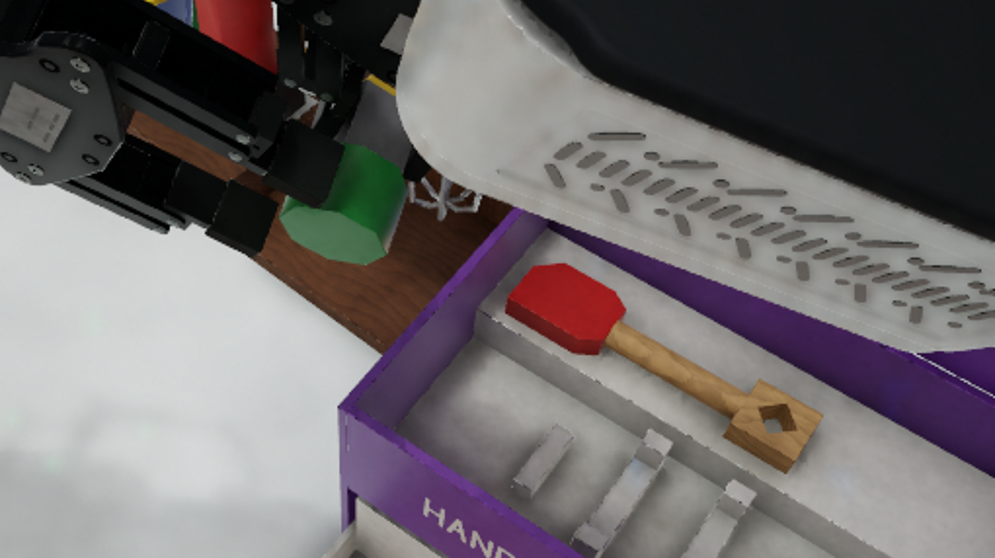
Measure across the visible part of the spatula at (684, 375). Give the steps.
Physical span ≈ 12.1 cm
Opposite edges: (520, 279), (804, 446)
Span in pixels = √((804 − 520)² + (446 − 279)²) = 329 px
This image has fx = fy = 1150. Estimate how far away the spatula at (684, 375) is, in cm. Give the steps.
Depth = focal length × physical span ÷ span in pixels = 1150 × 12.1 ÷ 329 = 42.3 cm
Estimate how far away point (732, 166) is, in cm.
11.8
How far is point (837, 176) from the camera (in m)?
0.112
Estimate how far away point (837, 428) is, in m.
0.427
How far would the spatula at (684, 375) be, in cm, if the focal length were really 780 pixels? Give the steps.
Depth = focal length × physical span ÷ span in pixels = 780 × 12.1 ÷ 329 = 28.7 cm
